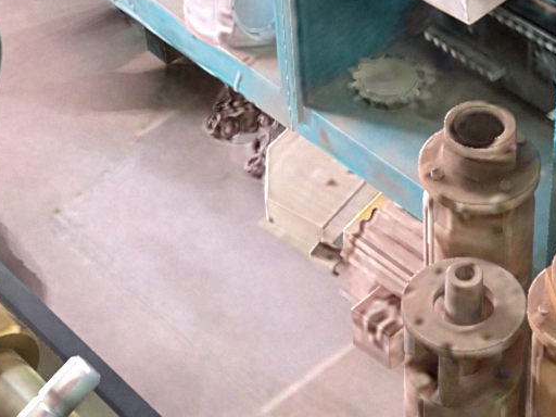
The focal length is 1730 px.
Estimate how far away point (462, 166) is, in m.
1.878
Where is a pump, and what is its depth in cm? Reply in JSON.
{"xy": [470, 350], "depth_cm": 182.1}
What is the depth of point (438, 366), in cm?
193.2
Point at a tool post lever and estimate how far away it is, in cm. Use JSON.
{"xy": [63, 393], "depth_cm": 83.4}
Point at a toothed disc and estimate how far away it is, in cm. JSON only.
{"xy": [392, 92], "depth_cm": 230.3}
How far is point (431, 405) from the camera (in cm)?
190.6
